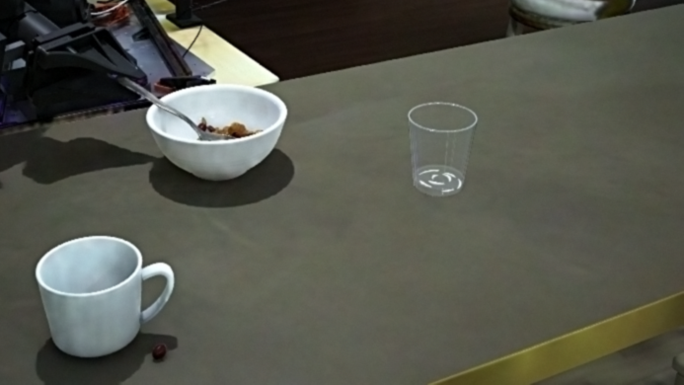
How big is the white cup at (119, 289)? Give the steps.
Physical size ≈ 11.1 cm
Opposite edges: (44, 309), (173, 275)
Size in the image = √((173 − 44)² + (309 − 275)²) = 133 px
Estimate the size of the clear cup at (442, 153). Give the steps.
Physical size ≈ 10.9 cm
Opposite edges: (442, 102), (442, 196)
Size in the image = 196 − 102 = 94 px
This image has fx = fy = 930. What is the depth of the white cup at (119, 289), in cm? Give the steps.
Depth = focal length × physical size / size in the image = 930 × 11.1 / 133 = 77.6 cm
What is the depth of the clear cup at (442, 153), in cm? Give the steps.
Depth = focal length × physical size / size in the image = 930 × 10.9 / 94 = 107.8 cm
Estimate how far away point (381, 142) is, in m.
1.178
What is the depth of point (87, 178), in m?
1.096
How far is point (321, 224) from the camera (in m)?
1.000
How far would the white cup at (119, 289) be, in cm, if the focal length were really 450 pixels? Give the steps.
Depth = focal length × physical size / size in the image = 450 × 11.1 / 133 = 37.6 cm
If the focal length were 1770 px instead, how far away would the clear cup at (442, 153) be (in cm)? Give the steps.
Depth = focal length × physical size / size in the image = 1770 × 10.9 / 94 = 205.2 cm
